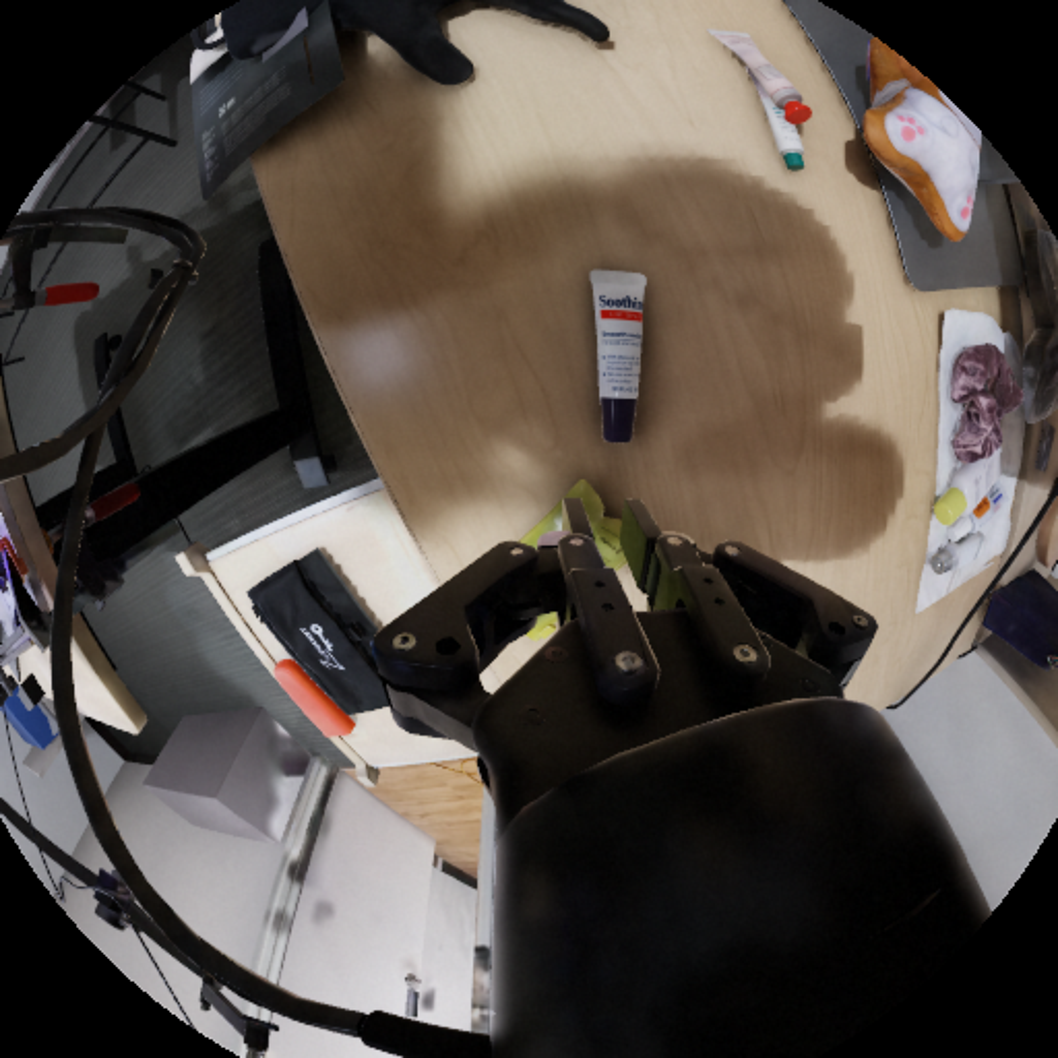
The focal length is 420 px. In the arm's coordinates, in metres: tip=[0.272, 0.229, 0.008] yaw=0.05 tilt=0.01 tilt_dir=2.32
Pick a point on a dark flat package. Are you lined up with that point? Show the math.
Dark flat package: at (209, 189)
Spot straight below the gripper: (589, 491)
Gap right in the picture ≈ -0.228 m
Gap up in the picture ≈ 0.198 m
Picture right, in the arm's axes = (cos(yaw), sin(yaw)) = (cos(0.05), sin(0.05)) = (0.999, 0.050)
Picture up, in the arm's axes = (-sin(yaw), cos(yaw)) = (-0.050, 0.999)
Move = gap right × picture right + gap up × picture up = -0.228 × (0.999, 0.050) + 0.198 × (-0.050, 0.999) = (-0.238, 0.186) m
Goal = tip + move = (0.272, 0.229) + (-0.238, 0.186) = (0.034, 0.415) m
Length of the move = √((-0.238)² + 0.186²) = 0.302 m
Lined up (within 0.02 m)? 0.302 ≥ 0.02, so no
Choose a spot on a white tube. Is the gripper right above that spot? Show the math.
White tube: at (625, 364)
Spot straight below the gripper: (589, 491)
Gap right in the picture ≈ 0.014 m
Gap up in the picture ≈ 0.062 m
Picture right, in the arm's axes = (cos(yaw), sin(yaw)) = (cos(0.05), sin(0.05)) = (0.999, 0.050)
Picture up, in the arm's axes = (-sin(yaw), cos(yaw)) = (-0.050, 0.999)
Move = gap right × picture right + gap up × picture up = 0.014 × (0.999, 0.050) + 0.062 × (-0.050, 0.999) = (0.011, 0.063) m
Goal = tip + move = (0.272, 0.229) + (0.011, 0.063) = (0.283, 0.292) m
Length of the move = √(0.011² + 0.063²) = 0.064 m
Lined up (within 0.02 m)? 0.064 ≥ 0.02, so no
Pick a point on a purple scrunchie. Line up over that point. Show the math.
Purple scrunchie: at (976, 422)
Spot straight below the gripper: (589, 491)
Gap right in the picture ≈ 0.297 m
Gap up in the picture ≈ 0.071 m
Picture right, in the arm's axes = (cos(yaw), sin(yaw)) = (cos(0.05), sin(0.05)) = (0.999, 0.050)
Picture up, in the arm's axes = (-sin(yaw), cos(yaw)) = (-0.050, 0.999)
Move = gap right × picture right + gap up × picture up = 0.297 × (0.999, 0.050) + 0.071 × (-0.050, 0.999) = (0.293, 0.086) m
Goal = tip + move = (0.272, 0.229) + (0.293, 0.086) = (0.565, 0.315) m
Length of the move = √(0.293² + 0.086²) = 0.305 m
Already lined up (within 0.02 m)? 0.305 ≥ 0.02, so no
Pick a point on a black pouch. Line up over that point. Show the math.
Black pouch: at (344, 662)
Spot straight below the gripper: (589, 491)
Gap right in the picture ≈ -0.201 m
Gap up in the picture ≈ -0.196 m
Picture right, in the arm's axes = (cos(yaw), sin(yaw)) = (cos(0.05), sin(0.05)) = (0.999, 0.050)
Picture up, in the arm's axes = (-sin(yaw), cos(yaw)) = (-0.050, 0.999)
Move = gap right × picture right + gap up × picture up = -0.201 × (0.999, 0.050) + (-0.196) × (-0.050, 0.999) = (-0.191, -0.206) m
Goal = tip + move = (0.272, 0.229) + (-0.191, -0.206) = (0.081, 0.023) m
Length of the move = √((-0.191)² + (-0.206)²) = 0.281 m
Already lined up (within 0.02 m)? 0.281 ≥ 0.02, so no
